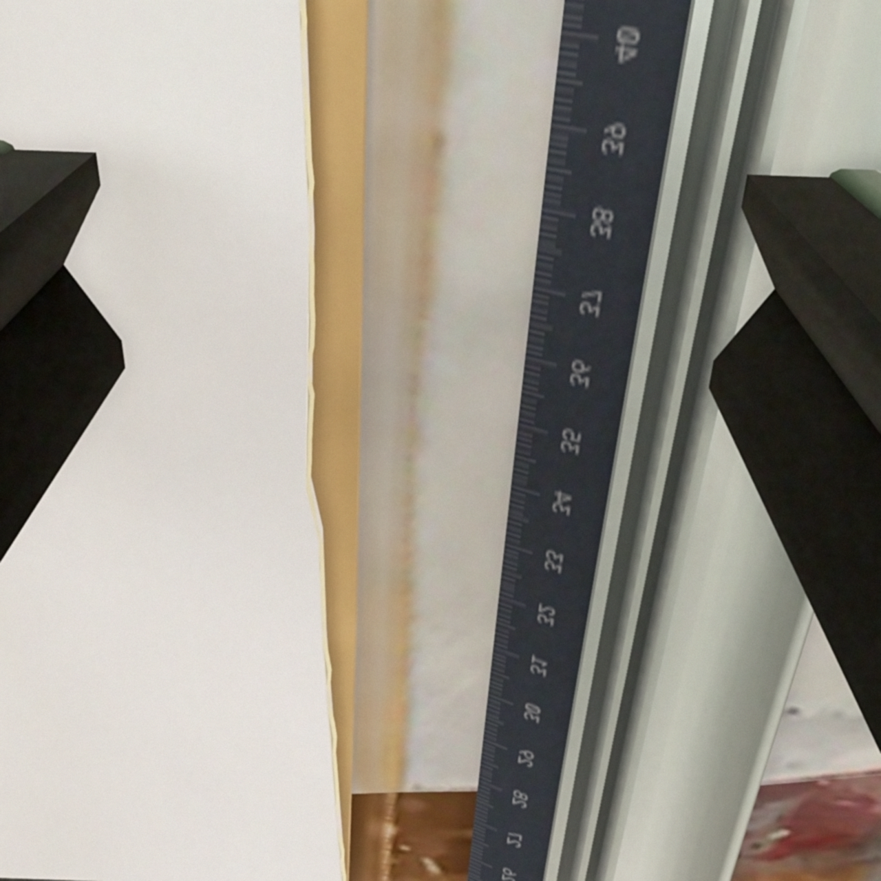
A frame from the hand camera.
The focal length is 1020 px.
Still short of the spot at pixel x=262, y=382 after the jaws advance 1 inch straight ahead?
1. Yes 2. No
2.
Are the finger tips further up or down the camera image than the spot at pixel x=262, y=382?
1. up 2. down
1.
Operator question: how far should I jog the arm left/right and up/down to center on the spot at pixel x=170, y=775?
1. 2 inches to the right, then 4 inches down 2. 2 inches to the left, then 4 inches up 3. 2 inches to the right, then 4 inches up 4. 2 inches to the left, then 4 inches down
4.
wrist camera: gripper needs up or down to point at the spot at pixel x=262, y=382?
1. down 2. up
1.
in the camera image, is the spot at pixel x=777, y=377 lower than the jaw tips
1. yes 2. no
1.
